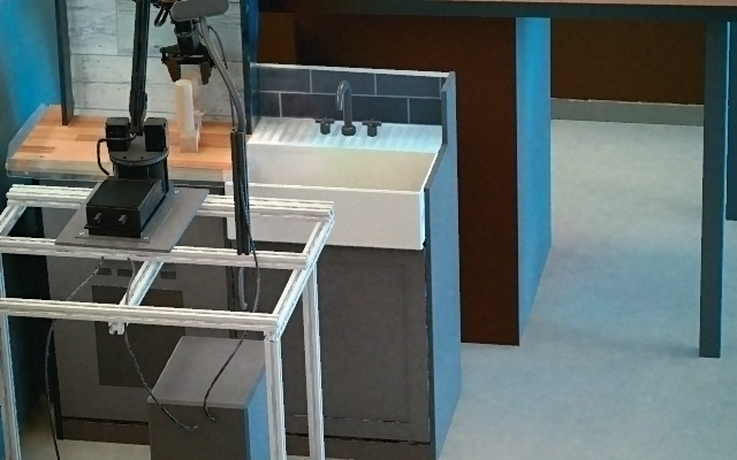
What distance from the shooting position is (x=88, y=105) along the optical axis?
519.8cm

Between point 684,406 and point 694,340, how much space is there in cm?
25.9

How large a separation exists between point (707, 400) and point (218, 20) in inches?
44.63

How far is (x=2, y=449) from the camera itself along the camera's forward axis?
17.012ft

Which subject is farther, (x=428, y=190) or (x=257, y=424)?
(x=428, y=190)

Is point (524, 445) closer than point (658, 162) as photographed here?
Yes

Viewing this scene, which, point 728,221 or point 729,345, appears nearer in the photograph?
point 729,345

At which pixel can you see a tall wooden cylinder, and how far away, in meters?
(181, 87), 5.007 meters

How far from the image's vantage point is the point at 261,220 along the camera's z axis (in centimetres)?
494.5

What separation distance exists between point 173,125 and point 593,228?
45.81 inches

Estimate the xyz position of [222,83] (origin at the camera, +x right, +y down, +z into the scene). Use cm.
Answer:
(-25.7, -25.9, 512.9)

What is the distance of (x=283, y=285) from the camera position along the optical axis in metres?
5.016

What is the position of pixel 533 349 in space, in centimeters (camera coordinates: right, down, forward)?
(31.3, 22.6, 550.1)

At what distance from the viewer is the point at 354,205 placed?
4899 mm

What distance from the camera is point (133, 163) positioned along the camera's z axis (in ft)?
15.194

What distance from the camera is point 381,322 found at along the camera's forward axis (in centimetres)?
501.0

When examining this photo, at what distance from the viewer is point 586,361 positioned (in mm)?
5449

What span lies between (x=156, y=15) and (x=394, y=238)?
60.1cm

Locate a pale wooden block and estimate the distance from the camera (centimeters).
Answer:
[191,146], 504.1 centimeters
